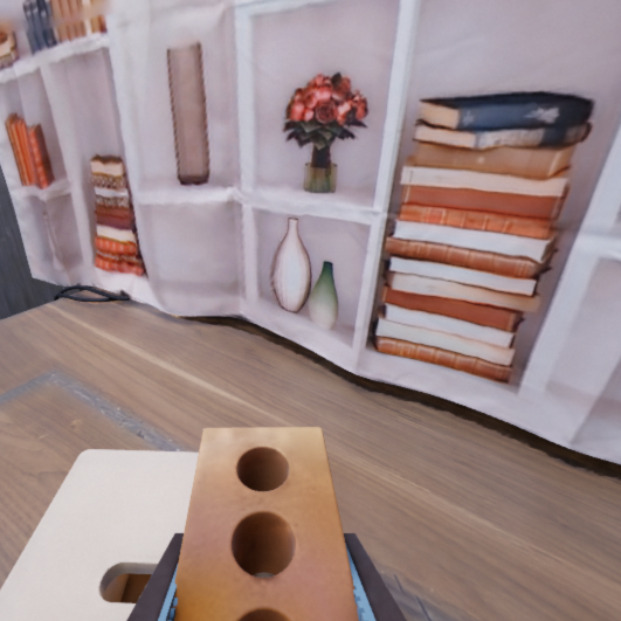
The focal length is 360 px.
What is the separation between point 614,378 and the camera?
0.354 metres

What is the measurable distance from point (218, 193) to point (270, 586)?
1.517 feet

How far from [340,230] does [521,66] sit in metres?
0.200

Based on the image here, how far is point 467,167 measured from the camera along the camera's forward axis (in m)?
0.347

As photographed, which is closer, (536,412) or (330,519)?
(330,519)

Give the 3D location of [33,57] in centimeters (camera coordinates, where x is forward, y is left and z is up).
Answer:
(53.0, 46.2, 42.0)

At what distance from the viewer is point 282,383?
472mm

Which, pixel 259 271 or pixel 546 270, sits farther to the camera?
pixel 259 271

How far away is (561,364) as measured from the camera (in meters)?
0.372

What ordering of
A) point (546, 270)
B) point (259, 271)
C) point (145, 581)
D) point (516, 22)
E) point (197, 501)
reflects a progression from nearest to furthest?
point (197, 501)
point (145, 581)
point (516, 22)
point (546, 270)
point (259, 271)

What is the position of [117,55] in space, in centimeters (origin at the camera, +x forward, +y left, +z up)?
(46.2, 27.2, 35.7)

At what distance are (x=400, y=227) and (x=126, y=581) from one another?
14.79 inches

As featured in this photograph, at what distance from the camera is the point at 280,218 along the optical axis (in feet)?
1.492

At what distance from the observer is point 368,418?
43.3 cm

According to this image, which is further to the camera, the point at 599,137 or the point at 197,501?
the point at 599,137

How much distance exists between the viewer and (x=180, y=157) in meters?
0.481

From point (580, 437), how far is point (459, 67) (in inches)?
13.70

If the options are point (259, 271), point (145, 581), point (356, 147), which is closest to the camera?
point (145, 581)

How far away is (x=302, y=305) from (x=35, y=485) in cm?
34.3

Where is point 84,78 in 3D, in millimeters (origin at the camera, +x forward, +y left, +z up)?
(508, 353, 360)

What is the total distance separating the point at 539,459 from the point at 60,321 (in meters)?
0.679

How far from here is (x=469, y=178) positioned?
34.9 cm

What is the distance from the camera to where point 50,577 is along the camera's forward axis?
156mm
